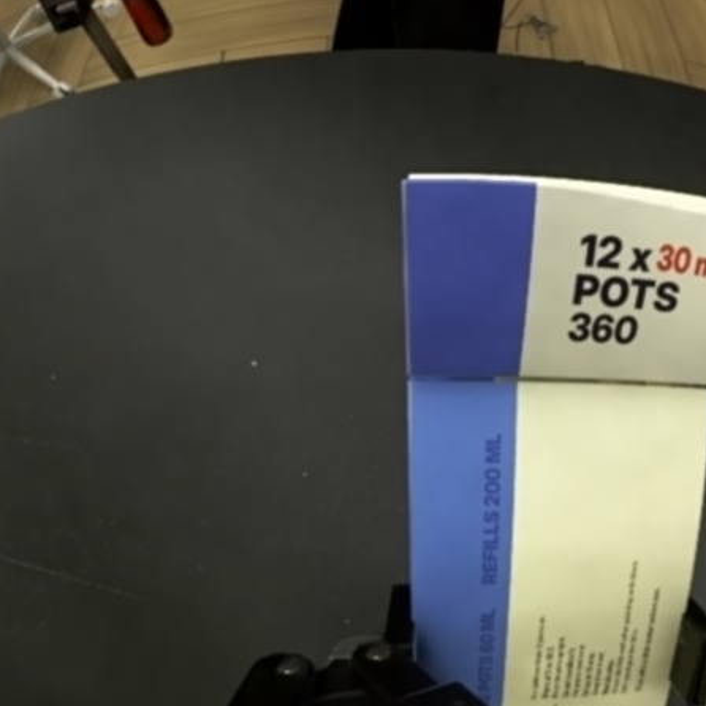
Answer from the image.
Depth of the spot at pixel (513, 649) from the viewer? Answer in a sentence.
I'd say 11.9 cm.
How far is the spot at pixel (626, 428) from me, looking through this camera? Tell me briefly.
11.6 cm or so.
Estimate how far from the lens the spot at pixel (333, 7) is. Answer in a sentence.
Its depth is about 138.9 cm.
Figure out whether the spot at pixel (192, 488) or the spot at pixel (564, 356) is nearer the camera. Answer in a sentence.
The spot at pixel (564, 356) is in front.
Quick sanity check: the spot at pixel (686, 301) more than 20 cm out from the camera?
No
